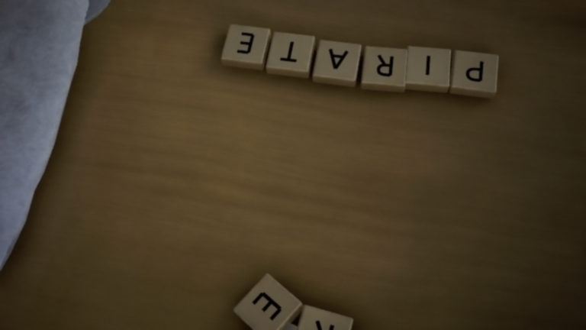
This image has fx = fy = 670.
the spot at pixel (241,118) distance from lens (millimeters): 290
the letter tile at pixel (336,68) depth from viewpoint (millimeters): 289
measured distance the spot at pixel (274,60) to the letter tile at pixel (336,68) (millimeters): 27
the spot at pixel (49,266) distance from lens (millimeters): 268
